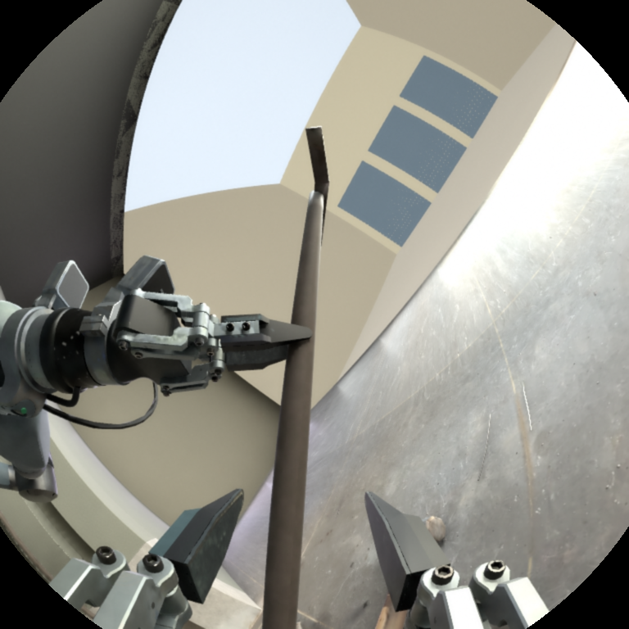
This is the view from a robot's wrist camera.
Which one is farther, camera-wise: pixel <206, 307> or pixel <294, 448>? Pixel <206, 307>
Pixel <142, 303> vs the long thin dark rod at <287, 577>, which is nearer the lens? The long thin dark rod at <287, 577>
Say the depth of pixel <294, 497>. 4.5 inches
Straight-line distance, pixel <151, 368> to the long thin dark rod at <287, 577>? 6.2 inches
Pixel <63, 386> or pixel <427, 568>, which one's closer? Pixel <427, 568>
